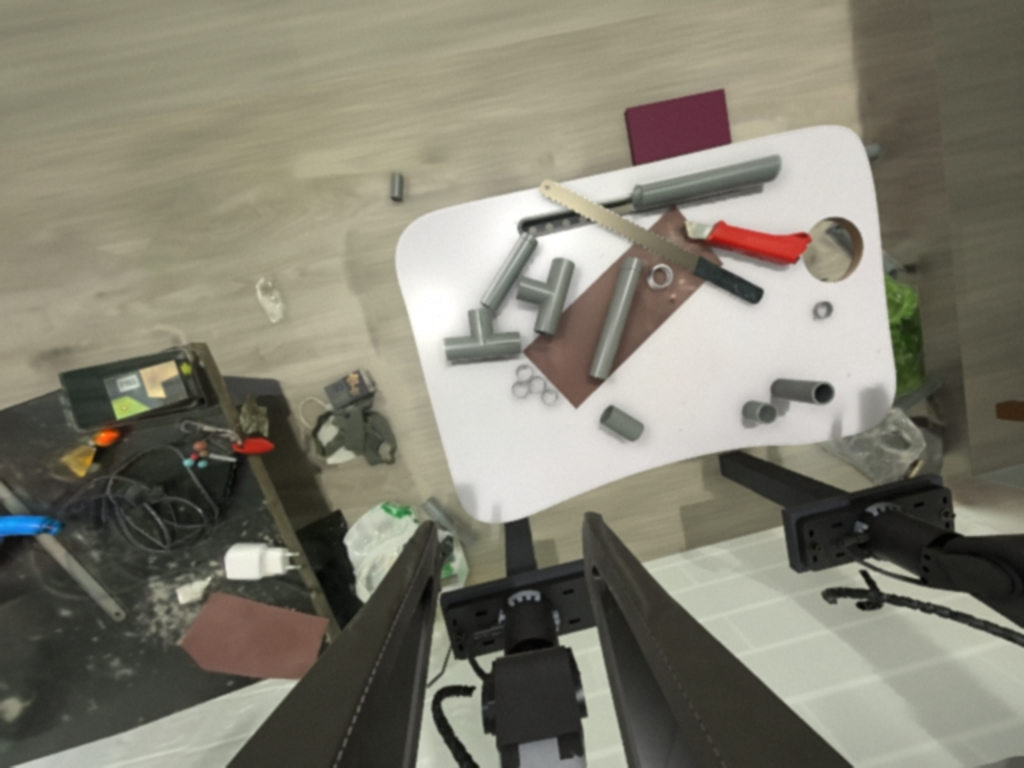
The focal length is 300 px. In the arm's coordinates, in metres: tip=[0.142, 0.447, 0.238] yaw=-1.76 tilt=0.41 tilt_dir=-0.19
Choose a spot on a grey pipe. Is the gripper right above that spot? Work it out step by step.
Grey pipe: at (511, 271)
Where the gripper would land: (502, 404)
Gap right in the image ≈ 0.015 m
Gap up in the image ≈ 0.150 m
Image right, in the arm's axes = (cos(yaw), sin(yaw)) = (cos(-1.76), sin(-1.76)) = (-0.188, -0.982)
Image up, in the arm's axes = (-sin(yaw), cos(yaw)) = (0.982, -0.188)
Move = gap right * image right + gap up * image up = 0.015 * (-0.188, -0.982) + 0.150 * (0.982, -0.188) = (0.144, -0.043) m
Goal = tip + move = (0.142, 0.447) + (0.144, -0.043) = (0.286, 0.404) m
Length of the move = sqrt(0.144^2 + (-0.043)^2) = 0.150 m
Lined up (within 0.02 m)? 0.150 >= 0.02, so no
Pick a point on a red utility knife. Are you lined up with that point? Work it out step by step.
Red utility knife: at (784, 247)
Where the gripper would land: (502, 404)
Gap right in the image ≈ 0.330 m
Gap up in the image ≈ 0.171 m
Image right, in the arm's axes = (cos(yaw), sin(yaw)) = (cos(-1.76), sin(-1.76)) = (-0.188, -0.982)
Image up, in the arm's axes = (-sin(yaw), cos(yaw)) = (0.982, -0.188)
Move = gap right * image right + gap up * image up = 0.330 * (-0.188, -0.982) + 0.171 * (0.982, -0.188) = (0.106, -0.356) m
Goal = tip + move = (0.142, 0.447) + (0.106, -0.356) = (0.248, 0.091) m
Length of the move = sqrt(0.106^2 + (-0.356)^2) = 0.371 m
Lined up (within 0.02 m)? 0.371 >= 0.02, so no
